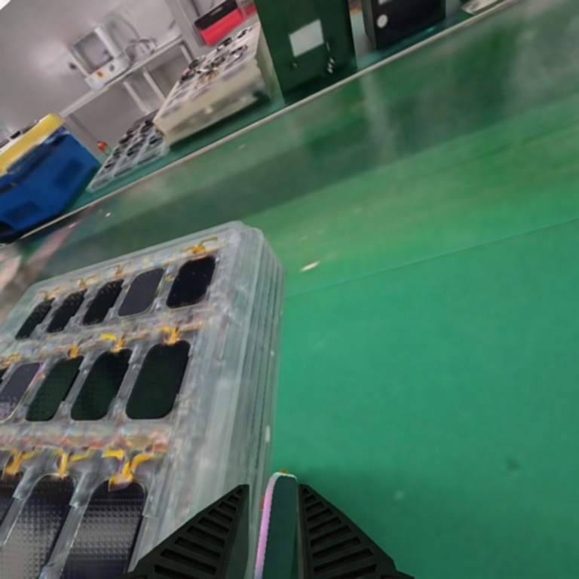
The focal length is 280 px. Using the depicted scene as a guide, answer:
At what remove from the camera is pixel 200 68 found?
634 mm

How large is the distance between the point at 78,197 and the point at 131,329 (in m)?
0.702

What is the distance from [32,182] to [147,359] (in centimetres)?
70.0

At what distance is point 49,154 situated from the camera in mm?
654

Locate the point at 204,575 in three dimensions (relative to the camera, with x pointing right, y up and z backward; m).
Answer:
(-0.023, -0.076, -0.073)

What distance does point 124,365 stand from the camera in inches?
7.03

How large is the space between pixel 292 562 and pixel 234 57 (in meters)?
0.741

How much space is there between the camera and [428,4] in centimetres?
42.9

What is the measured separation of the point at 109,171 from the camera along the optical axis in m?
0.673

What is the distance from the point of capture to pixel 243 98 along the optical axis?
1.769 feet

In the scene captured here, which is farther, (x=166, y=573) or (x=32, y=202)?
(x=32, y=202)

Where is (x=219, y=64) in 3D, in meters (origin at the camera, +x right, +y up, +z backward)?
(-0.150, 0.483, -0.593)

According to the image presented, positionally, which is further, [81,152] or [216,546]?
[81,152]

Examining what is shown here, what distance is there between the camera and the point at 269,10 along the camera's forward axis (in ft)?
1.364

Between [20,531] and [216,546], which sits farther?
[20,531]

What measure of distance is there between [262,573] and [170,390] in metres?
0.090

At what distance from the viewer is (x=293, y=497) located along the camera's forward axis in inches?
5.80
